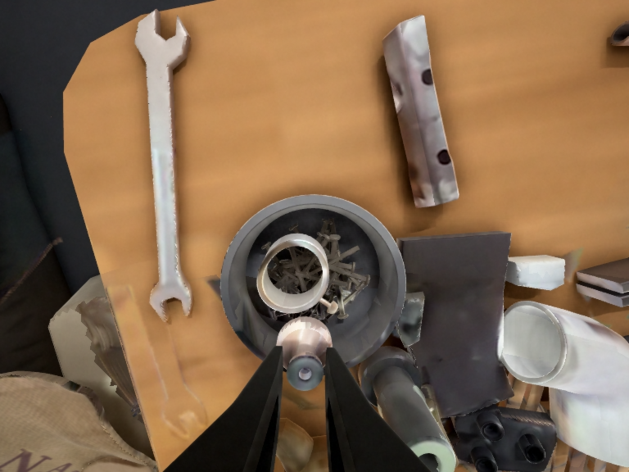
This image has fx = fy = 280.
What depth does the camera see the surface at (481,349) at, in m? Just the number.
0.137
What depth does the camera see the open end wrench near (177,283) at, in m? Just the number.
0.136
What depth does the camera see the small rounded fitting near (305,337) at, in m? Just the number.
0.104
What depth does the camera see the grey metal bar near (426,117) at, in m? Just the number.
0.115
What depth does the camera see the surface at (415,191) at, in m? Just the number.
0.125
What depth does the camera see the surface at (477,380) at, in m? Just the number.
0.139
